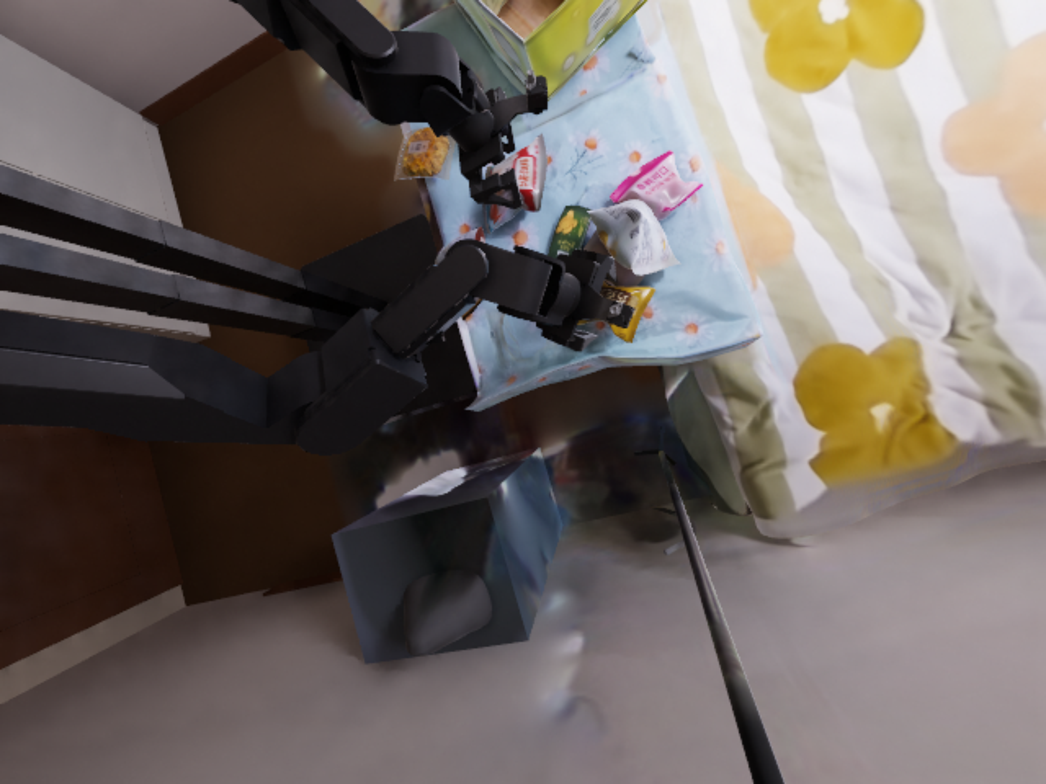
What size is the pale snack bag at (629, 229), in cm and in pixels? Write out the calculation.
Real span: about 10.5 cm
Edges: (616, 204), (651, 272)
Span in pixels = sqrt((651 - 616)^2 + (272 - 204)^2) = 76 px
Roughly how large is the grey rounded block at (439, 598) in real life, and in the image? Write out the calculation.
Real span: about 13.9 cm
Edges: (431, 573), (454, 641)
Span in pixels = sqrt((454 - 431)^2 + (641 - 573)^2) = 72 px
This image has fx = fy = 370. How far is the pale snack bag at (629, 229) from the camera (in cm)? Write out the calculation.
Distance from the camera = focal length * real span / span in pixels = 370 * 10.5 / 76 = 51.1 cm
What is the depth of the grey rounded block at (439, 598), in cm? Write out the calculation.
Distance from the camera = focal length * real span / span in pixels = 370 * 13.9 / 72 = 71.4 cm
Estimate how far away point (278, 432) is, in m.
0.434
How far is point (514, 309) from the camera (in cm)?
41.4
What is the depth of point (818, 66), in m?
0.683
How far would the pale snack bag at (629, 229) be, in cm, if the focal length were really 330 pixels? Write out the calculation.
Distance from the camera = focal length * real span / span in pixels = 330 * 10.5 / 76 = 45.6 cm
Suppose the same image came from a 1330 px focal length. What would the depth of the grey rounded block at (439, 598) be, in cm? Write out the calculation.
Distance from the camera = focal length * real span / span in pixels = 1330 * 13.9 / 72 = 256.8 cm
